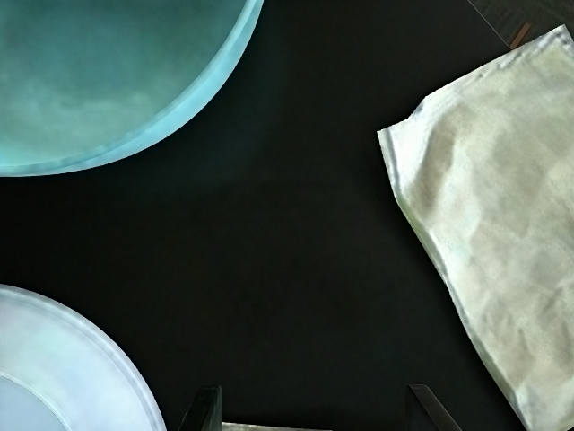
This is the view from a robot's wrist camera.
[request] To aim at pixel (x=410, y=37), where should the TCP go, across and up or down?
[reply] The move is 4.9 centimetres to the right and 14.5 centimetres up.
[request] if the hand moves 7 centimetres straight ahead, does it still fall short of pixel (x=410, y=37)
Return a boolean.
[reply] False
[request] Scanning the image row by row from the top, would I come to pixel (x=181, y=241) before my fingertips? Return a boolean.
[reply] True.
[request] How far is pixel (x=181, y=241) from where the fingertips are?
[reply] Approximately 9.3 centimetres.
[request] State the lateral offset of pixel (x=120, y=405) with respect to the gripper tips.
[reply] About 8.4 centimetres to the left.
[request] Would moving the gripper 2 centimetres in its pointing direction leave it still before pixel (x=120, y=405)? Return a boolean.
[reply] True
